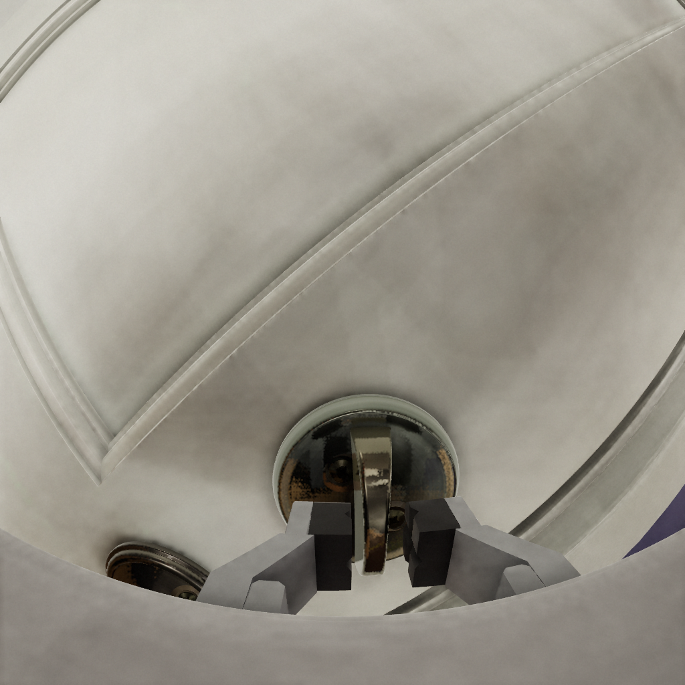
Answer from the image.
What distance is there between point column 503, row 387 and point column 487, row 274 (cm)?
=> 3.8 centimeters
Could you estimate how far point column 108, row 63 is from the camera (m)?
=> 0.112 meters
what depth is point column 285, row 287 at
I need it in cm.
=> 10.9 centimeters
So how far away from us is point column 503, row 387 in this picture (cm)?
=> 10.7 centimeters
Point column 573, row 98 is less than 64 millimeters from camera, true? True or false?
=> false
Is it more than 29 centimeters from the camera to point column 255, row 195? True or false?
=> false
